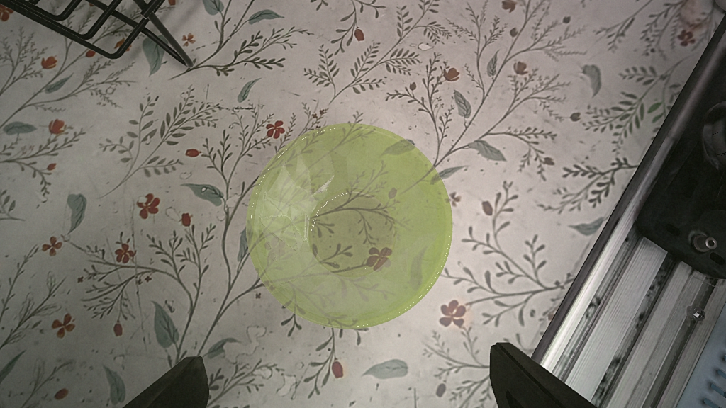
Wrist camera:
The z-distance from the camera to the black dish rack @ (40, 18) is 152 millimeters.
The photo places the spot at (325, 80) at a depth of 224 millimeters.
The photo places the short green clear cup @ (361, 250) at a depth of 197 millimeters.
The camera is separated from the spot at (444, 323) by 199 millimeters.
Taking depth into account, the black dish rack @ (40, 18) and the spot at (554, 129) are 329 millimeters apart.
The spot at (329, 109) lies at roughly 221 millimeters from the camera.
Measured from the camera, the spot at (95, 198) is 205 millimeters away.
